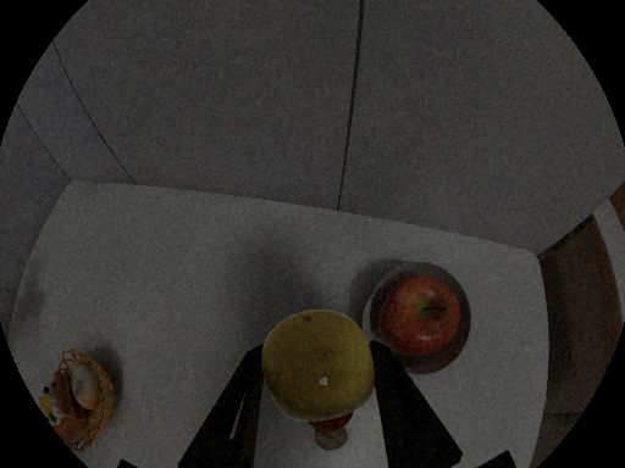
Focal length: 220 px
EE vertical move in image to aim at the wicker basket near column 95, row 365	Down
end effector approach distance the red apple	5cm
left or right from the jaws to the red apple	Right
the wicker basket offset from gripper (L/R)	27cm left
